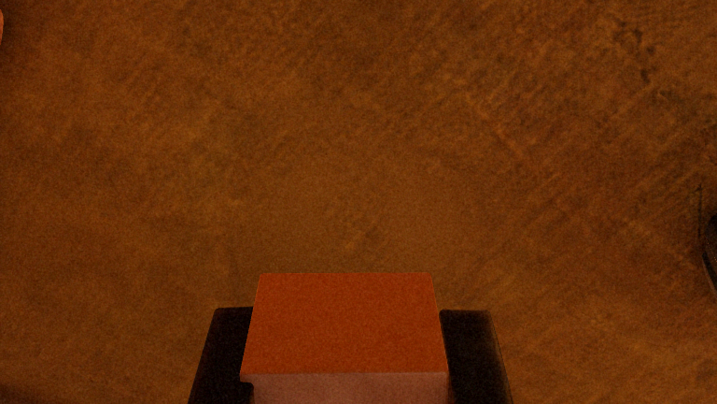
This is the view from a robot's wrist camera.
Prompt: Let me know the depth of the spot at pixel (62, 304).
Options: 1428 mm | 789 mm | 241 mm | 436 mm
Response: 241 mm

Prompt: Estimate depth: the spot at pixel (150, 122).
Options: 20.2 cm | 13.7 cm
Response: 20.2 cm

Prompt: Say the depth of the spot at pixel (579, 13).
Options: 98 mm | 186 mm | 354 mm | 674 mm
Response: 186 mm

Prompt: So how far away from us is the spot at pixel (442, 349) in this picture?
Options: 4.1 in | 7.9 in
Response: 4.1 in

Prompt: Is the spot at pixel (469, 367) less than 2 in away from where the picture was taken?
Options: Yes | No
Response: No

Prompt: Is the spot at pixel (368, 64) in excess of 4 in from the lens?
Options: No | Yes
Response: Yes

